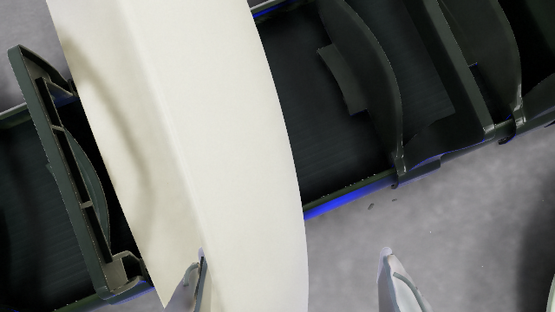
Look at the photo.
Prompt: Would a 29 cm advance of the TCP along its approach vector fall short of pixel (x=4, y=138)?
Response: No

Prompt: On which side, left or right, of the fingers is pixel (x=4, y=138)?
Response: For pixel (x=4, y=138), it's left.

Prompt: From the wrist camera view, how far is pixel (x=494, y=208) from the fingertips?
Response: 16.6 cm away.

Prompt: What's the approach-axis offset to pixel (x=345, y=185) from the fingertips?
Response: 9.8 cm or so.

